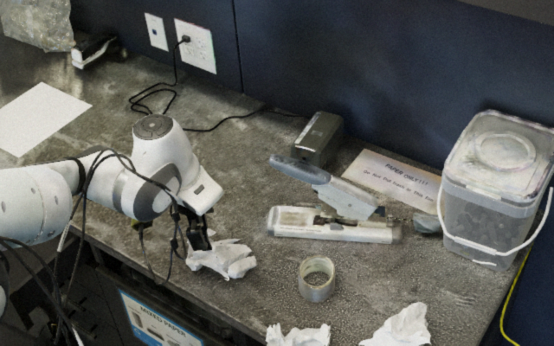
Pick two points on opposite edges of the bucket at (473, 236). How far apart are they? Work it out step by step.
Real size ≈ 21.4 cm
Opposite edges: (439, 221), (546, 217)
Apparent size = sqrt((546 - 439)^2 + (221 - 217)^2) = 107 px
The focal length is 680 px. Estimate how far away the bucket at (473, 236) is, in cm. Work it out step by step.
Distance from the camera = focal length * real size / apparent size = 680 * 21.4 / 107 = 136.0 cm
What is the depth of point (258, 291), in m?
1.455
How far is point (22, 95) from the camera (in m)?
2.014
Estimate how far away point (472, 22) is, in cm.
138.5
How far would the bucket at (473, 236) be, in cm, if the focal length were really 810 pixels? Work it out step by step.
Distance from the camera = focal length * real size / apparent size = 810 * 21.4 / 107 = 162.0 cm
